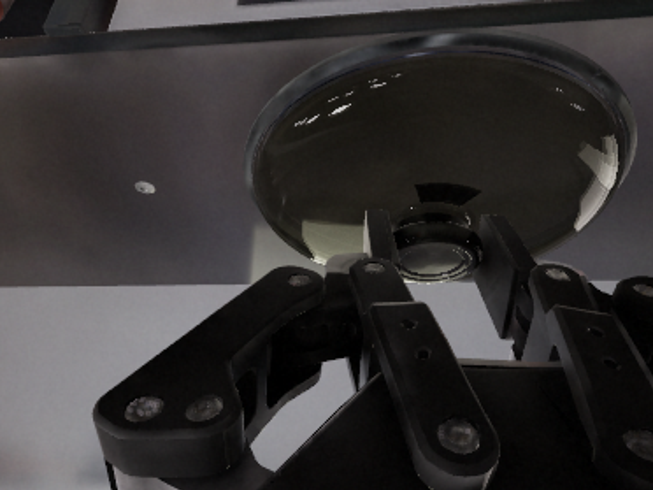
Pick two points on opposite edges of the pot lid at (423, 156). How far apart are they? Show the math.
Physical size ≈ 11.4 cm
Opposite edges: (244, 179), (637, 130)
Size in pixels = √((637 - 244)² + (179 - 130)²) = 396 px
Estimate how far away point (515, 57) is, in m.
0.128
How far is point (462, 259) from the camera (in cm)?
16.3
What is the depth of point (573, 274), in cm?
12.3
